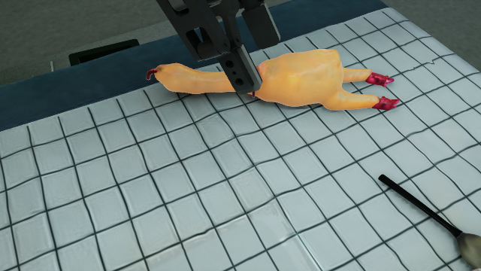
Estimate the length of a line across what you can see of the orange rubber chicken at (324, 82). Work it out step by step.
Real span ≈ 7.1 cm
Edges: (323, 106), (327, 49)
Span in the image = √((327 − 323)² + (106 − 49)²) = 57 px
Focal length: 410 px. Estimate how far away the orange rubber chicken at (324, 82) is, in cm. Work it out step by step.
Distance = focal length × real span ÷ span in the image = 410 × 7.1 ÷ 57 = 51.1 cm
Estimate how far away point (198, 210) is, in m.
0.433
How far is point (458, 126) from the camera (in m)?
0.512
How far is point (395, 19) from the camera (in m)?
0.661
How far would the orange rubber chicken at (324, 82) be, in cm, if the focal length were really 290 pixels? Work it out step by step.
Distance = focal length × real span ÷ span in the image = 290 × 7.1 ÷ 57 = 36.1 cm
